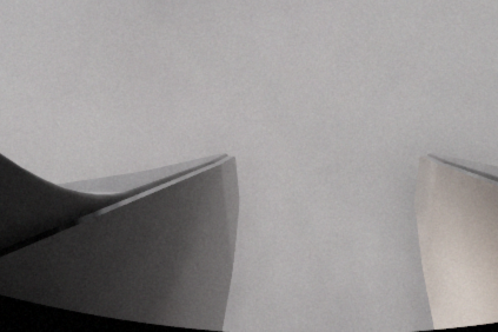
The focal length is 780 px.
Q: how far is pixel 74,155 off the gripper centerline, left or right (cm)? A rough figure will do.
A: 6 cm left
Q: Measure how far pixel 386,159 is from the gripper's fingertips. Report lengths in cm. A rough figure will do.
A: ~5 cm
